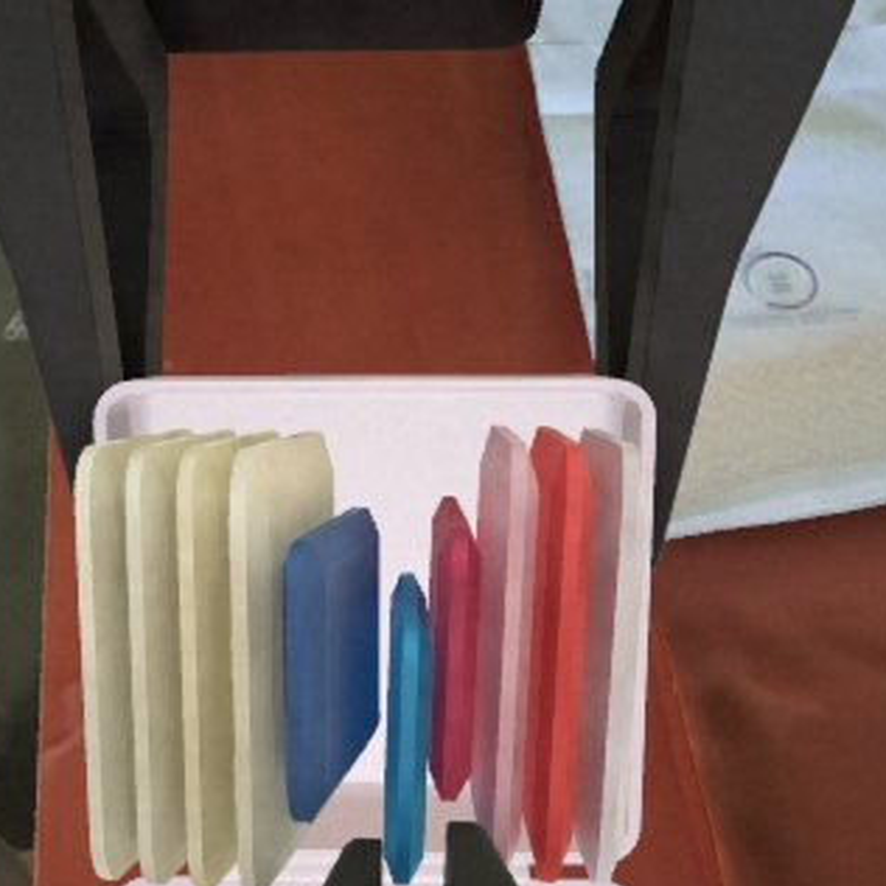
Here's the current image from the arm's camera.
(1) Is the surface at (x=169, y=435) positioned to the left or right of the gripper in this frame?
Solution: left
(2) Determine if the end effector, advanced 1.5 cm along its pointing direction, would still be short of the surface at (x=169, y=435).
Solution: yes
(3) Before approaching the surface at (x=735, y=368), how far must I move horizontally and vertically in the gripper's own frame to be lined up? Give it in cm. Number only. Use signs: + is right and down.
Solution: (10.5, 5.9)
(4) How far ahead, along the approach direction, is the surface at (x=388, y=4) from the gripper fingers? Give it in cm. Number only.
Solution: 8.8
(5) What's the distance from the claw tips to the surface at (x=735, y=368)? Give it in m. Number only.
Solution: 0.308
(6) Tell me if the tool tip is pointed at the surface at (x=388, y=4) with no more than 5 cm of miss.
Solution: no
